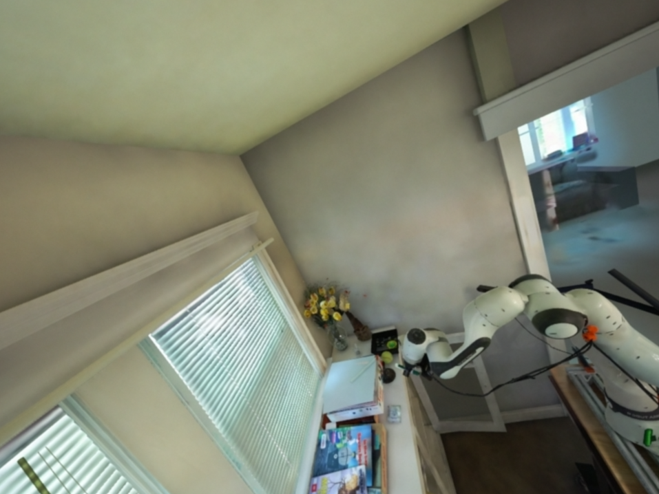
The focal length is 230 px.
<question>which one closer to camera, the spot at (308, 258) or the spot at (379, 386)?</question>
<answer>The nearer one is the spot at (379, 386).</answer>
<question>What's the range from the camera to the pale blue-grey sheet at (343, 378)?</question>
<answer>The depth is 1.20m.</answer>
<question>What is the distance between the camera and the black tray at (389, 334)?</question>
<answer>About 1.50m from the camera.</answer>
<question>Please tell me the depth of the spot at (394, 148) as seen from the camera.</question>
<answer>Roughly 1.25m from the viewpoint.</answer>
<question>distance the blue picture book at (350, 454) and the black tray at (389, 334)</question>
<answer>Straight line: 0.70m.</answer>
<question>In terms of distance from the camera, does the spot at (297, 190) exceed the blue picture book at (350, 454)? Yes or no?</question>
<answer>yes</answer>
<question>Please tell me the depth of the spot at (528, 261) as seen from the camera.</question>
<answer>The depth is 1.32m.</answer>
